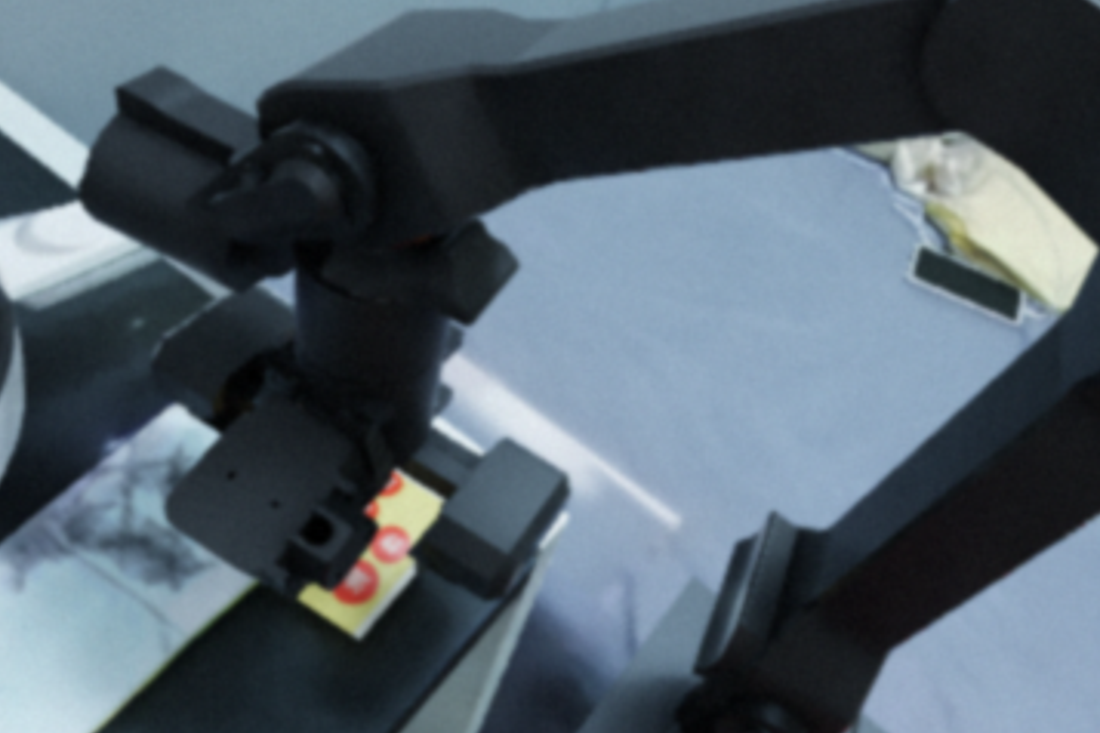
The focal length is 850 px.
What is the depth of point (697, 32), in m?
0.197
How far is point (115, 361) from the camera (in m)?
0.491
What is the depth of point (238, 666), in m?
0.402
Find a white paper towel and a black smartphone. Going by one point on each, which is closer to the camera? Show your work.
White paper towel: at (78, 595), depth: about 39.9 cm
Black smartphone: at (972, 281), depth: about 122.0 cm
Comparison: 39.9 < 122.0
Closer to the camera: white paper towel
